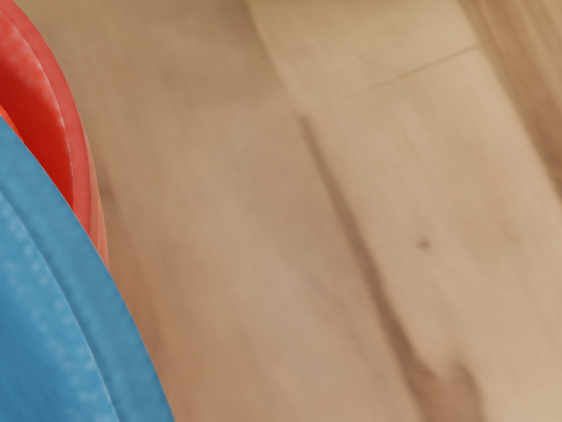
Measured from the camera, point (71, 306) is eight centimetres away.
From point (132, 239) to point (497, 397) it is nine centimetres.
Point (497, 397) appears at a camera distance of twenty-eight centimetres.
Point (400, 189) sits thirty centimetres from the camera.
Point (189, 132) lies at a distance from point (512, 209) of about eight centimetres.
Point (300, 314) has a depth from the camera of thirty centimetres.
